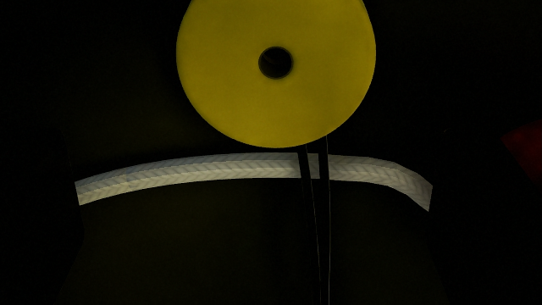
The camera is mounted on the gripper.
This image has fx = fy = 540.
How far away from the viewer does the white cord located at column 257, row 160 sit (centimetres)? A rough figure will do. 11 centimetres
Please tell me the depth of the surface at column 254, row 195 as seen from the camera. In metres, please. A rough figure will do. 0.12 metres
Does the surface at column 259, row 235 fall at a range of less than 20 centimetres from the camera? yep
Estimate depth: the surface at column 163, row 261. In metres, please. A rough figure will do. 0.13 metres
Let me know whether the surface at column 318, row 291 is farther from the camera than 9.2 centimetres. yep
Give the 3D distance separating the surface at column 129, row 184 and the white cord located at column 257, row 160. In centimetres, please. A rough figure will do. 3 centimetres
